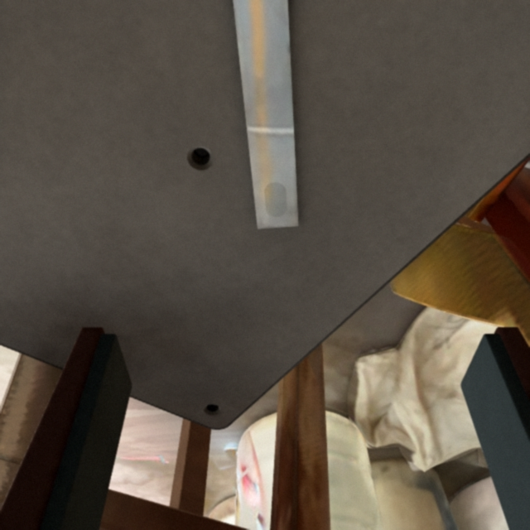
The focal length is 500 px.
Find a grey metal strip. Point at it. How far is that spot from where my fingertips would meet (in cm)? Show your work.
Where the fingertips would meet: pixel (295, 316), depth ≈ 12.0 cm
Grey metal strip: pixel (261, 60), depth ≈ 20.9 cm
Ahead = object depth - fingertip depth = 20.9 - 12.0 = 8.9 cm
Right of the fingertips ≈ -0.9 cm
Down from the fingertips ≈ -9.9 cm
Distance = √(ahead² + right² + down²) = √(8.9² + (-0.9)² + (-9.9)²) = 13.3 cm
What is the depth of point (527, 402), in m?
0.091
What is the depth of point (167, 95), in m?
0.221
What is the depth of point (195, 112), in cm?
22.6
